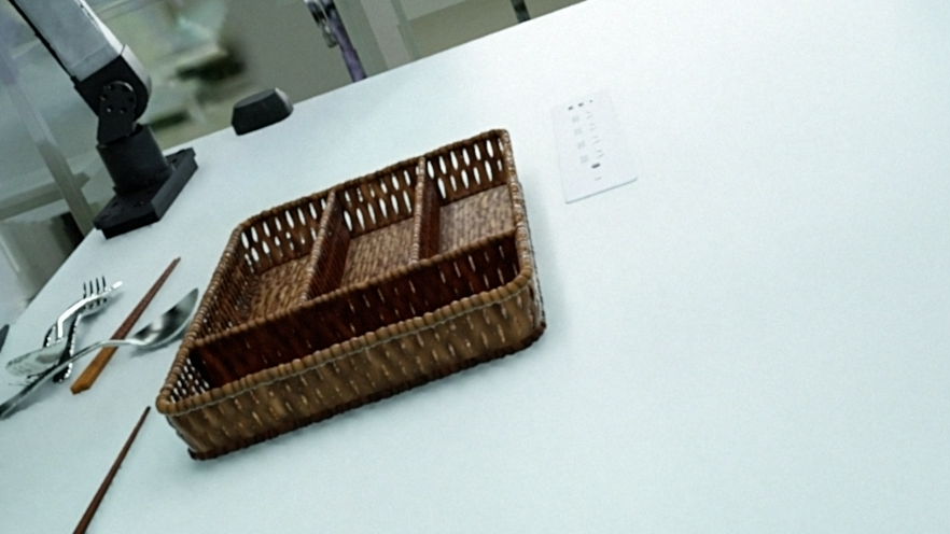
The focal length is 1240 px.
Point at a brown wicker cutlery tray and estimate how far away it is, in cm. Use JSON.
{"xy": [288, 340], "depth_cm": 82.7}
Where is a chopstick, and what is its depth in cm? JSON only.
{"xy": [102, 492], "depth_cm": 76.6}
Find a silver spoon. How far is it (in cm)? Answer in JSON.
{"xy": [151, 336], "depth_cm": 99.4}
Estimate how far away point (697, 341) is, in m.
0.691
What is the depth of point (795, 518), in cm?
52.5
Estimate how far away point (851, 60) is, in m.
1.033
